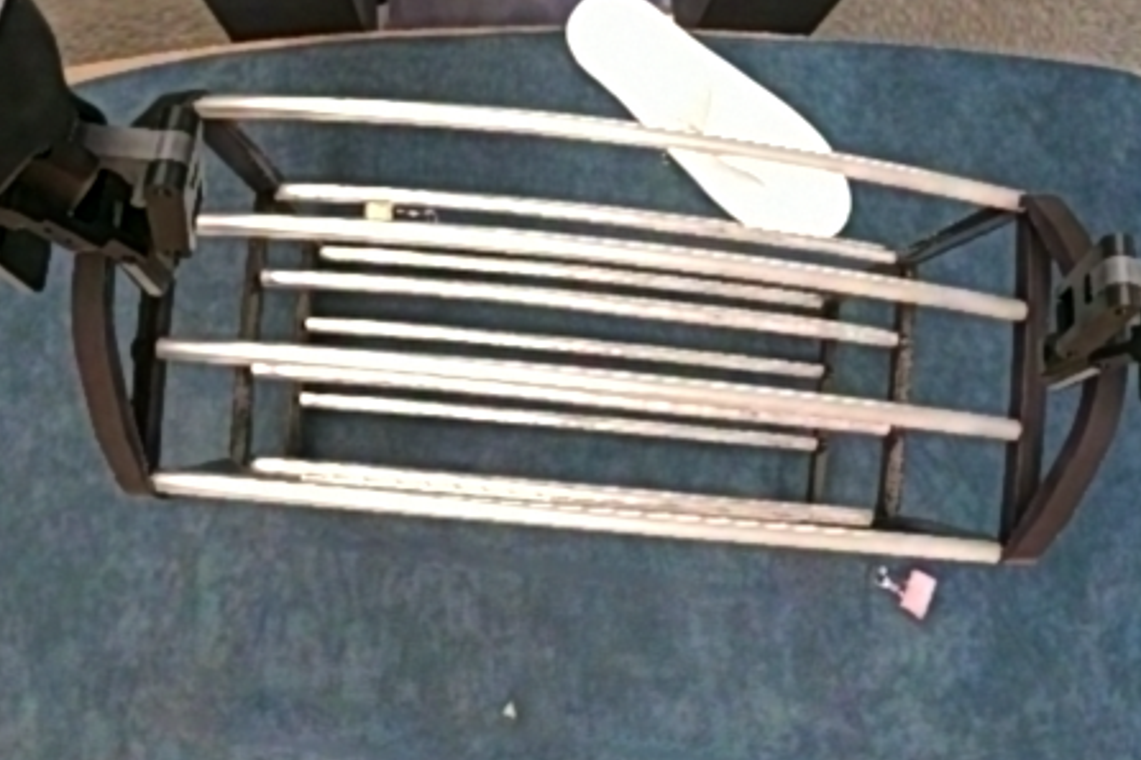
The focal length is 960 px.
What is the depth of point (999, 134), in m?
0.79
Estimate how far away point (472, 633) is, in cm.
77.6
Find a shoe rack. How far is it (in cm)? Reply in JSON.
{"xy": [126, 418], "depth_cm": 34.5}
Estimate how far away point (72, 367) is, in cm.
71.1
